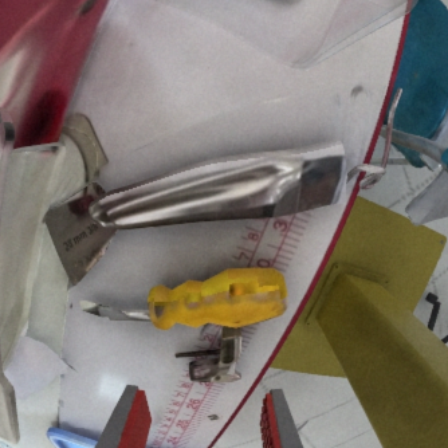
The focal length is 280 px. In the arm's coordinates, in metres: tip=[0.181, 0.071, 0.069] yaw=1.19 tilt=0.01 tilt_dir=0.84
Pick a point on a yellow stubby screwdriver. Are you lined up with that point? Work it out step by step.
Yellow stubby screwdriver: at (264, 298)
Where the gripper would land: (207, 355)
Error right in the image ≈ 0.024 m
Error up in the image ≈ 0.045 m
Image right, in the arm's axes = (cos(yaw), sin(yaw)) = (cos(1.19), sin(1.19)) = (0.372, 0.928)
Image up, in the arm's axes = (-sin(yaw), cos(yaw)) = (-0.928, 0.372)
Move = error right · image right + error up · image up = 0.024 · (0.372, 0.928) + 0.045 · (-0.928, 0.372) = (-0.033, 0.039) m
Goal = tip + move = (0.181, 0.071) + (-0.033, 0.039) = (0.148, 0.110) m
Distance to move = √((-0.033)² + 0.039²) = 0.051 m
Lined up (within 0.02 m)? 0.051 ≥ 0.02, so no
